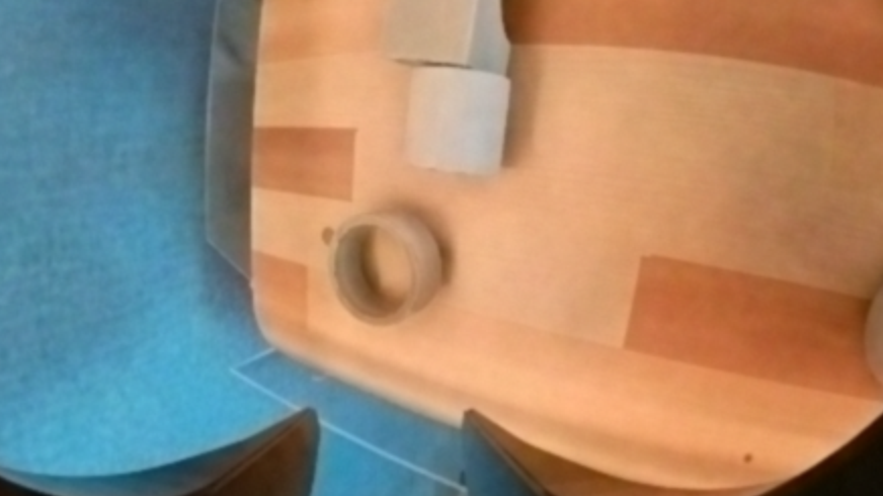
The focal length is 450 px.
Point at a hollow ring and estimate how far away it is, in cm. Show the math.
Location: (426, 290)
Opposite edges: (384, 211), (384, 325)
Span in pixels = 325 − 211 = 114 px
Actual span ≈ 4.0 cm
Depth = focal length × actual span ÷ span in pixels = 450 × 4.0 ÷ 114 = 15.8 cm
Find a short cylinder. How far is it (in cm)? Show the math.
Location: (472, 126)
Opposite edges: (450, 171), (462, 69)
Span in pixels = √((462 − 450)² + (171 − 69)²) = 103 px
Actual span ≈ 2.8 cm
Depth = focal length × actual span ÷ span in pixels = 450 × 2.8 ÷ 103 = 12.2 cm
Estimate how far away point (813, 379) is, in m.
0.09
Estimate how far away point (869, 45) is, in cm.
7.0
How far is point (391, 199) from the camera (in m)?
0.17
